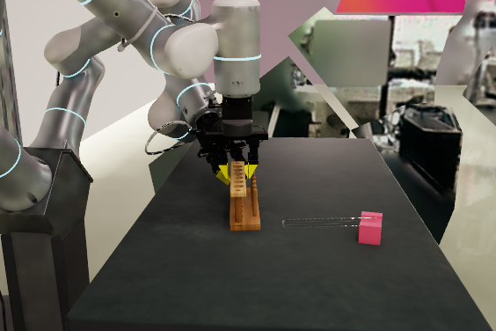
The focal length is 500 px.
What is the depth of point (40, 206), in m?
1.299
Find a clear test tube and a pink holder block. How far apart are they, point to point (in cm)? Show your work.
Clear test tube: pixel (309, 223), depth: about 106.6 cm
Pink holder block: pixel (371, 233), depth: about 100.5 cm
Difference across the image: about 11.7 cm
Depth difference = 106.6 - 100.5 = 6.1 cm
Straight-line distance = sqrt(difference across the image^2 + depth difference^2) = sqrt(11.7^2 + 6.1^2) = 13.2 cm
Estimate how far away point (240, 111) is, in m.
1.088
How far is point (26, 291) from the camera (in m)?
1.449
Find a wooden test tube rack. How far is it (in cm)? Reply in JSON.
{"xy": [246, 202], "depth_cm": 120.3}
